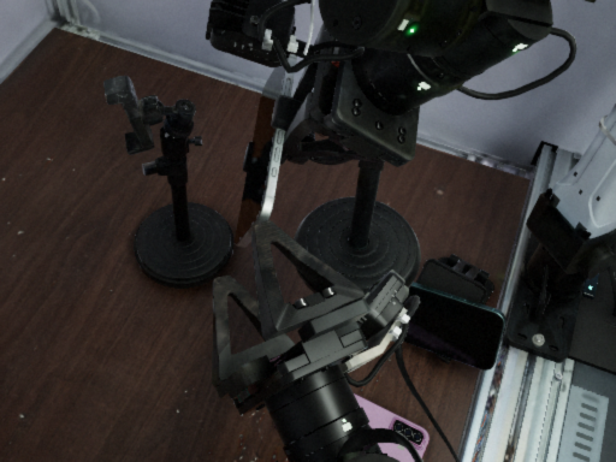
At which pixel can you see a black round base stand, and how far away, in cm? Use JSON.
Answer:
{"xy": [191, 242], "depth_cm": 82.8}

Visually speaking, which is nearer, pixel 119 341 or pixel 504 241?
pixel 119 341

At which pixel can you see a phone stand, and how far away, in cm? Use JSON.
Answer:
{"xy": [448, 274], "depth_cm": 73.9}

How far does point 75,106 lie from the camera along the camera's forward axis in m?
0.97

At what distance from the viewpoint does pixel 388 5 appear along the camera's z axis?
32.8 cm

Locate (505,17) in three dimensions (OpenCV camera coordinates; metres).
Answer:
(0.100, -0.108, 0.370)

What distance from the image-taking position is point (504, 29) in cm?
37.6

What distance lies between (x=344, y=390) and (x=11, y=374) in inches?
16.64

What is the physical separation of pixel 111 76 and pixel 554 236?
0.62 m

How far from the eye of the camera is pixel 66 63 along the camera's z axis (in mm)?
1016

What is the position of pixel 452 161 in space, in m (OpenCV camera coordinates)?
(0.189, -0.090, 0.954)

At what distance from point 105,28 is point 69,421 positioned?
65.0 cm

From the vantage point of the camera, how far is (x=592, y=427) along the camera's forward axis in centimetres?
75.2

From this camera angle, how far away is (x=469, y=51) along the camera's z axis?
1.294 feet

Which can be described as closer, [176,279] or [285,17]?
[285,17]

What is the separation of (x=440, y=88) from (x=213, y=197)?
0.51 m

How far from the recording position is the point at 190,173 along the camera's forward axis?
3.002 feet

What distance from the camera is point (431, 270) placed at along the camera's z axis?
746mm

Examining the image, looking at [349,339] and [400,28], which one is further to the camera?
[349,339]
